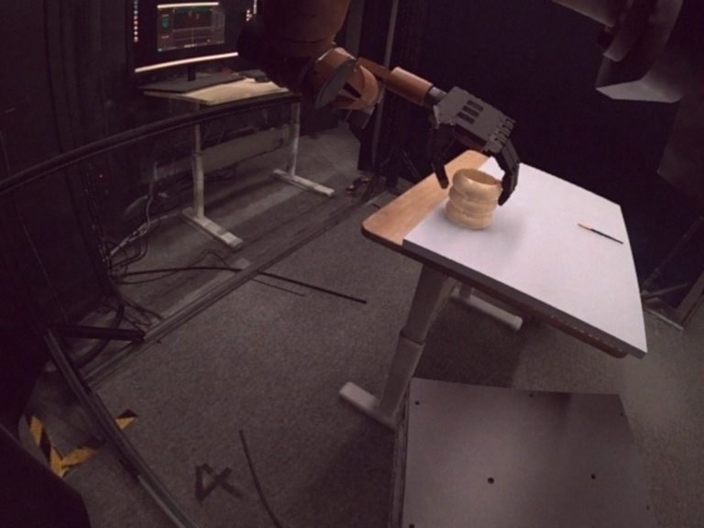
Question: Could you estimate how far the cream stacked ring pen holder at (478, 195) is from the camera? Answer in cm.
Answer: 65.5

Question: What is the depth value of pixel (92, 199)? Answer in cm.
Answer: 111.9

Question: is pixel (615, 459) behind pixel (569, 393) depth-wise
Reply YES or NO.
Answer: NO

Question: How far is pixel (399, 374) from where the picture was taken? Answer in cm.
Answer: 86.3

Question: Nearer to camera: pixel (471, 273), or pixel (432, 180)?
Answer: pixel (471, 273)

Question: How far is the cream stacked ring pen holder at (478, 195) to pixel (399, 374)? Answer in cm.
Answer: 47.4

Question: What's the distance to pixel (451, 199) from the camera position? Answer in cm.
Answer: 70.2

